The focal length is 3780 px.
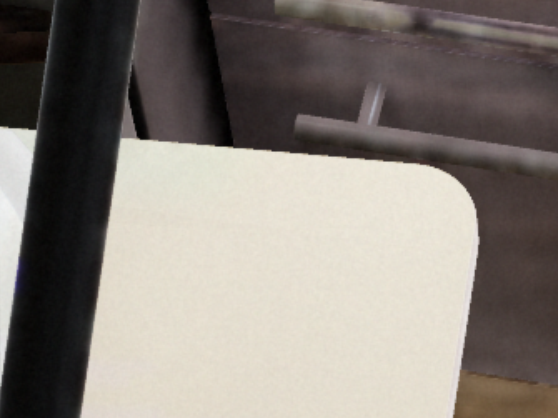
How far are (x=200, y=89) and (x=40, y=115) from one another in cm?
86.2

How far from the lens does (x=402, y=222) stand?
1.349 metres

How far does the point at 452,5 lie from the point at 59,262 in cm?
76.4

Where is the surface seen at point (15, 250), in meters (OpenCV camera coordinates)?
(-0.093, 0.015, 1.337)

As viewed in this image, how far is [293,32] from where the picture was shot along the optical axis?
1679 millimetres

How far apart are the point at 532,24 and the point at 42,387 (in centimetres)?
72.7

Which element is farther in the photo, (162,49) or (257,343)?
(162,49)

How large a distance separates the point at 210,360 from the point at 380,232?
0.078 m

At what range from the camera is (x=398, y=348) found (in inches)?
52.07

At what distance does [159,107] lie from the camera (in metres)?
1.669

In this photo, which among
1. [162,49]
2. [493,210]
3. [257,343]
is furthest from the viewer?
[493,210]

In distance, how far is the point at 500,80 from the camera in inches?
65.93

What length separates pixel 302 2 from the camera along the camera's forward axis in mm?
1600

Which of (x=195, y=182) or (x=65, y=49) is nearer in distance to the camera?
(x=65, y=49)

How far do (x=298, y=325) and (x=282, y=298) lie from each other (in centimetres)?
1.3

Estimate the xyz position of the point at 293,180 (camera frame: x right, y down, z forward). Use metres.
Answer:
(0.005, -0.010, 1.362)

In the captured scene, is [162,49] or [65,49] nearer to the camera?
[65,49]

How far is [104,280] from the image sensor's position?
1348mm

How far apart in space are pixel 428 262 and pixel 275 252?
5.5cm

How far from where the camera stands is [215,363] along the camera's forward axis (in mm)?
1326

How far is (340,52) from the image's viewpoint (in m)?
1.685

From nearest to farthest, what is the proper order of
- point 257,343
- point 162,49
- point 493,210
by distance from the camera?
point 257,343
point 162,49
point 493,210

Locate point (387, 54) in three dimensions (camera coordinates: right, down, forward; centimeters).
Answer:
(4.8, -6.9, 167.7)
